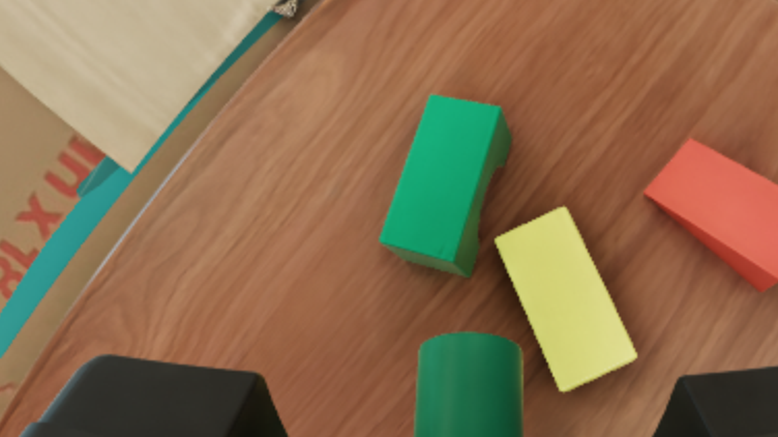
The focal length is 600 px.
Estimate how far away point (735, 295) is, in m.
0.200
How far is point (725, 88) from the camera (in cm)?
23.0
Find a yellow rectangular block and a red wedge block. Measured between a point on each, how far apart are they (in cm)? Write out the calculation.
Yellow rectangular block: at (549, 266), depth ~ 20.5 cm
Red wedge block: at (739, 204), depth ~ 19.7 cm
Gap in the image plane ~ 7.2 cm
Depth gap = 20.5 - 19.7 = 0.8 cm
Straight-line distance = sqrt(gap in the image plane**2 + depth gap**2) = sqrt(7.2**2 + 0.8**2) = 7.2 cm
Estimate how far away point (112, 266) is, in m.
0.267
